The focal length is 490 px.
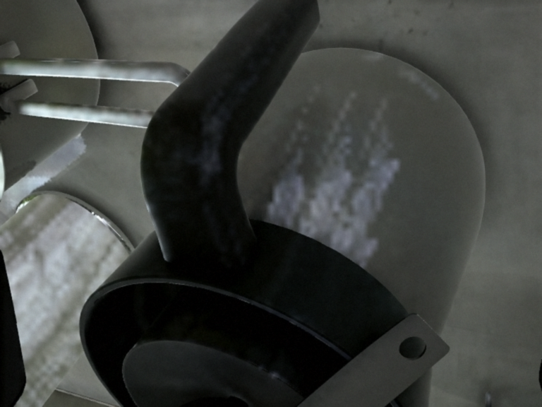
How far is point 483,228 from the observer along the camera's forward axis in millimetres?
299

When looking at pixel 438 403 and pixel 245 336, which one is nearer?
pixel 245 336

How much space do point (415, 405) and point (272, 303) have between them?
0.056 meters

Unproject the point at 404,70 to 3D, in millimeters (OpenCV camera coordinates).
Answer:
(64, -64, 236)

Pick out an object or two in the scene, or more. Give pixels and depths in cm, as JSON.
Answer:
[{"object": "metal utensil", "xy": [384, 376], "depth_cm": 13.5}]

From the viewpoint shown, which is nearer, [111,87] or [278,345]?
[278,345]

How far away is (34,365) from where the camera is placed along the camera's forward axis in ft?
1.143

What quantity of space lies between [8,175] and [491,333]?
330 millimetres

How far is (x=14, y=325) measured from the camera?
64 mm

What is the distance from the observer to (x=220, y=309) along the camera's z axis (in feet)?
0.534

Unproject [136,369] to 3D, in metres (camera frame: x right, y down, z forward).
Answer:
(-0.049, 0.061, 0.180)

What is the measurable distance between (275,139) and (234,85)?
56 mm

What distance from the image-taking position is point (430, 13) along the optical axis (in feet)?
0.784

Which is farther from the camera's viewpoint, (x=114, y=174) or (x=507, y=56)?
(x=114, y=174)

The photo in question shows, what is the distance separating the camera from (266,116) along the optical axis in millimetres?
213

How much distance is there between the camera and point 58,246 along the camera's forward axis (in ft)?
1.285

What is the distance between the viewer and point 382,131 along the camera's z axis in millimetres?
202

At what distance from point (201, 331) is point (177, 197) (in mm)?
47
